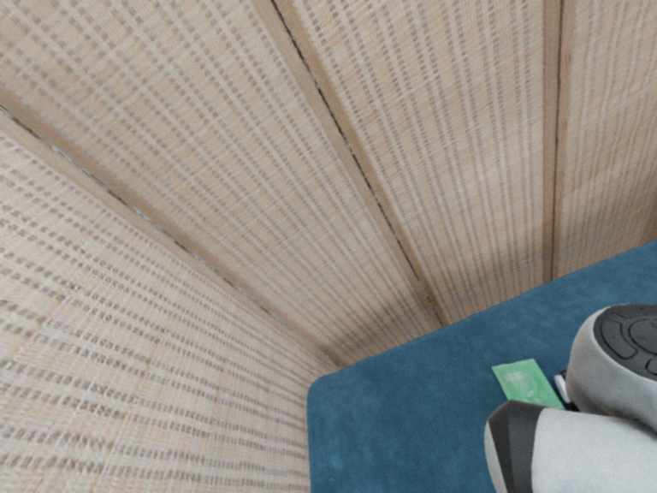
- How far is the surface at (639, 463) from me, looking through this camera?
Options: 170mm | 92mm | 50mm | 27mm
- 170mm
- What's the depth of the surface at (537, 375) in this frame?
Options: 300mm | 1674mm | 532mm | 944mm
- 532mm
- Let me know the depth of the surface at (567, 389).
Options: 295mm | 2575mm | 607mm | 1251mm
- 295mm
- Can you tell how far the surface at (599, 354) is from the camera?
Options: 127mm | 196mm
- 196mm
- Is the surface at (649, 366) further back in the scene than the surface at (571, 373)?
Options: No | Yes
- No
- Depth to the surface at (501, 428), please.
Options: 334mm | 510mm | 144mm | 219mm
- 219mm
